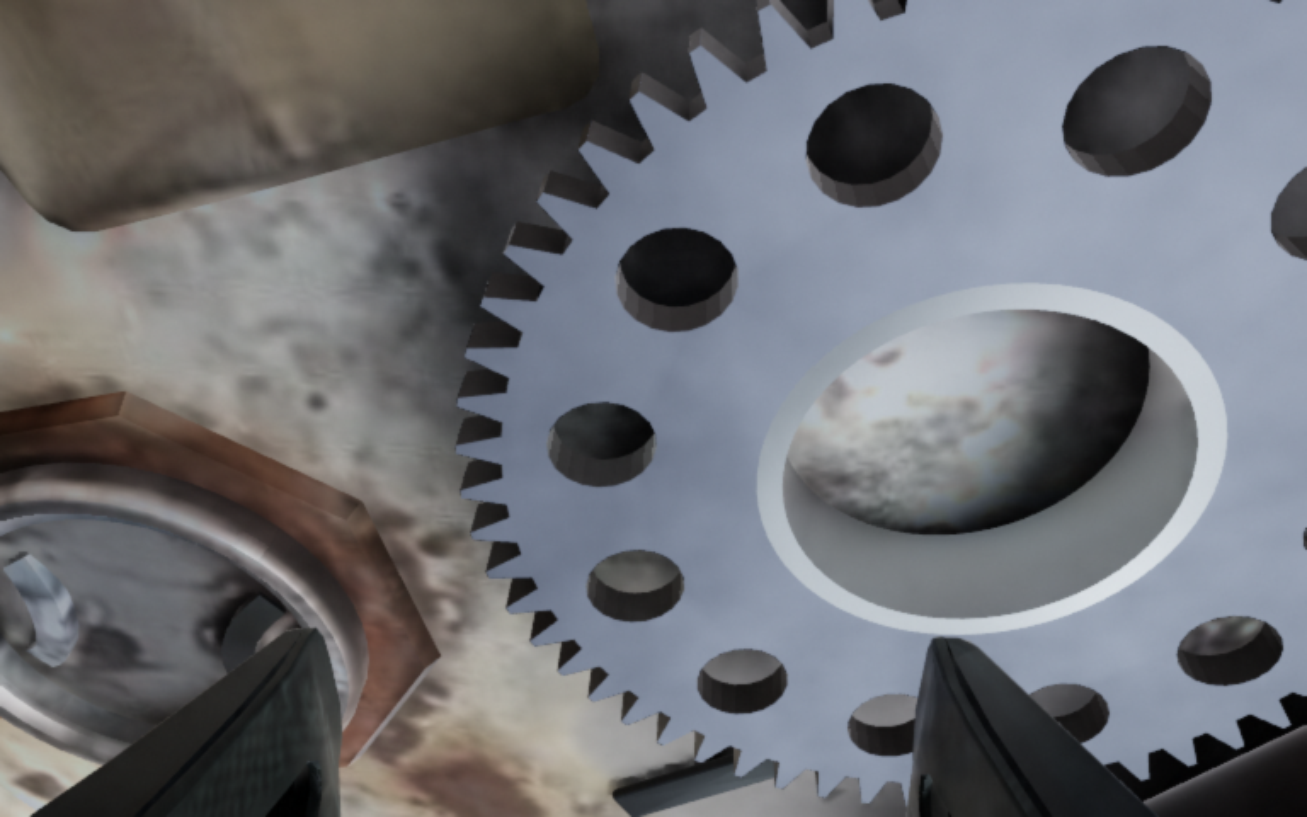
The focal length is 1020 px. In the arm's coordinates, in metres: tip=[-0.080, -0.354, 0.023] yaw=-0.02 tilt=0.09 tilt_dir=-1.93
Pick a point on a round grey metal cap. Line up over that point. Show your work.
Round grey metal cap: pixel (290, 565)
Spot straight below the gripper: (634, 499)
Error right in the picture ≈ -0.051 m
Error up in the picture ≈ -0.025 m
Picture right, in the arm's axes = (cos(yaw), sin(yaw)) = (cos(-0.02), sin(-0.02)) = (1.000, -0.020)
Picture up, in the arm's axes = (-sin(yaw), cos(yaw)) = (0.020, 1.000)
Move = error right × picture right + error up × picture up = -0.051 × (1.000, -0.020) + (-0.025) × (0.020, 1.000) = (-0.051, -0.024) m
Goal = tip + move = (-0.080, -0.354) + (-0.051, -0.024) = (-0.131, -0.378) m
Distance to move = √((-0.051)² + (-0.024)²) = 0.056 m
Lined up already (within 0.02 m)? 0.056 ≥ 0.02, so no
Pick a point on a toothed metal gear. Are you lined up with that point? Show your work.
Toothed metal gear: pixel (943, 220)
Spot straight below the gripper: (634, 499)
Error right in the picture ≈ 0.030 m
Error up in the picture ≈ 0.036 m
Picture right, in the arm's axes = (cos(yaw), sin(yaw)) = (cos(-0.02), sin(-0.02)) = (1.000, -0.020)
Picture up, in the arm's axes = (-sin(yaw), cos(yaw)) = (0.020, 1.000)
Move = error right × picture right + error up × picture up = 0.030 × (1.000, -0.020) + 0.036 × (0.020, 1.000) = (0.031, 0.035) m
Goal = tip + move = (-0.080, -0.354) + (0.031, 0.035) = (-0.049, -0.319) m
Distance to move = √(0.031² + 0.035²) = 0.047 m
Lined up (within 0.02 m)? 0.047 ≥ 0.02, so no
